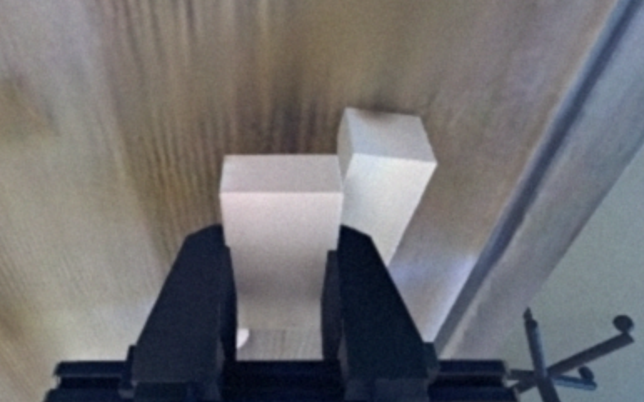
(1) Distance from camera to the point at column 79, row 372: does it exceed 12cm? Return a boolean.
Solution: False
(2) Estimate the distance between the camera and the flat block near column 282, row 221.
Solution: 11.2cm.
(3) Find the distance between the point at column 269, row 199 and the camera.
Solution: 10.7cm.
(4) what's the real distance the point at column 437, row 347 to the flat block near column 282, row 221
Solution: 22.4cm.
(5) am i right that the point at column 437, row 347 is further from camera than the point at column 469, row 287
Return a boolean.
Solution: True
(6) Who's closer to the camera, the point at column 526, row 165 or the point at column 431, row 384?
Solution: The point at column 431, row 384.
(7) How far into the scene is the point at column 252, row 117, counting from the camera?
Solution: 17.9cm.
